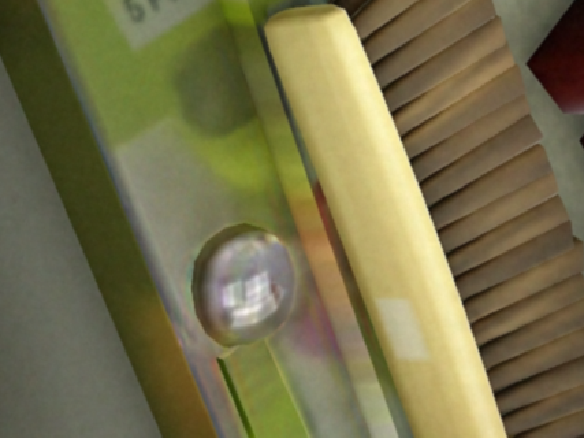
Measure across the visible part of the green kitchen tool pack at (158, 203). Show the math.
Actual size ≈ 7.3 cm
Endpoints: (75, 233), (274, 164)
Apparent size = √((274 − 75)² + (233 − 164)²) = 211 px
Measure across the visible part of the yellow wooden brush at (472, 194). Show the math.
Actual size ≈ 8.3 cm
Endpoints: (342, 240), (550, 167)
Apparent size = √((550 − 342)² + (240 − 167)²) = 220 px
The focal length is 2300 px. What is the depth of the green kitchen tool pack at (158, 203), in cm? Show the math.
Distance from the camera = focal length × actual size ÷ apparent size = 2300 × 7.3 ÷ 211 = 79.6 cm
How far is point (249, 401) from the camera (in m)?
0.78
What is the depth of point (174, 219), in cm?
76.6
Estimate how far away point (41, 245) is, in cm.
84.2
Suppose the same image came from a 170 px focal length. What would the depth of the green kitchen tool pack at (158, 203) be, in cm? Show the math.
Distance from the camera = focal length × actual size ÷ apparent size = 170 × 7.3 ÷ 211 = 5.9 cm
